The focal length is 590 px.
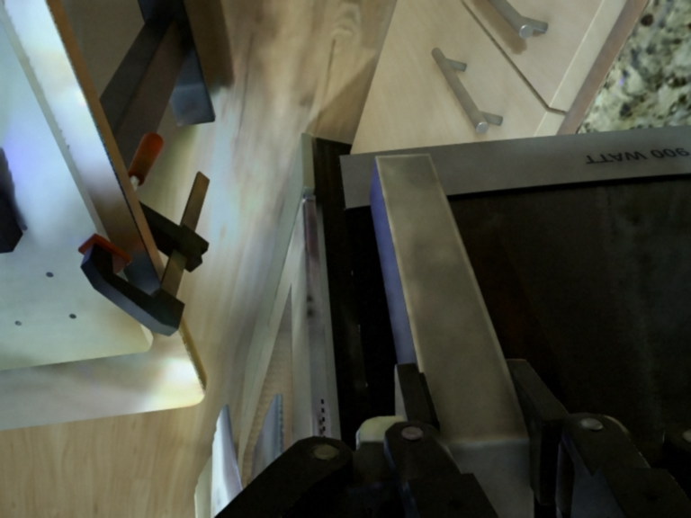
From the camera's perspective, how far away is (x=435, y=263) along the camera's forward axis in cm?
19.2

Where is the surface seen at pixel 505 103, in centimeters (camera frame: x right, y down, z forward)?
(14.9, -14.5, 55.2)

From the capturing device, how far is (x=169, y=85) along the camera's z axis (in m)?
0.95

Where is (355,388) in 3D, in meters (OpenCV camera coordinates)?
(0.013, 0.164, 0.746)

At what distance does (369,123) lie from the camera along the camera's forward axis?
1088 millimetres

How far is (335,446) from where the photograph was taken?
0.12 meters

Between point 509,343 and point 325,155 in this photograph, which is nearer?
point 509,343

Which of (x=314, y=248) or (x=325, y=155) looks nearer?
(x=314, y=248)

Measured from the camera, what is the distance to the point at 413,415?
0.14m

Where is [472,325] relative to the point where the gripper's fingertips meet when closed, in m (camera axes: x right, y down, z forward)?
(0.004, -0.019, 0.000)

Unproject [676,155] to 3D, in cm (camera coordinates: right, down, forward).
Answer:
(16.9, -5.3, 30.2)

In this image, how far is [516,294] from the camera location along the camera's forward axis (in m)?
0.23

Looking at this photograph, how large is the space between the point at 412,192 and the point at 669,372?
108mm

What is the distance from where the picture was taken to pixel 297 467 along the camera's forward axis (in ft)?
0.37

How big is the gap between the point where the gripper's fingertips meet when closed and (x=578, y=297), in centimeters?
8.7

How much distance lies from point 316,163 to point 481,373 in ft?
3.53

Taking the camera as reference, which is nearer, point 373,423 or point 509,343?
point 373,423

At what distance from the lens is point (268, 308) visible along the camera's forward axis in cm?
132.2

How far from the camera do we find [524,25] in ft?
1.54

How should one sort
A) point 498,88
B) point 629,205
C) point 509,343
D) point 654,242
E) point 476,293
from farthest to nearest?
point 498,88, point 629,205, point 654,242, point 509,343, point 476,293

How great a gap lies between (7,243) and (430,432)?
434mm

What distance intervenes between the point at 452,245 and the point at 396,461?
9.9 centimetres

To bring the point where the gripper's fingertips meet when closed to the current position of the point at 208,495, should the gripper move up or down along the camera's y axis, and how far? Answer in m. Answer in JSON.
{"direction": "down", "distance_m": 0.364}

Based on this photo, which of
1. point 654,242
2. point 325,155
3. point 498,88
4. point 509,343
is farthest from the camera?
point 325,155

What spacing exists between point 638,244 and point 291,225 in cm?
93.9

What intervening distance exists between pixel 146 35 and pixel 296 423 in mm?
666

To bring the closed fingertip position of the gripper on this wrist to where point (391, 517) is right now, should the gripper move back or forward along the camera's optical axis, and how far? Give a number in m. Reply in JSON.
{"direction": "back", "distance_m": 0.052}
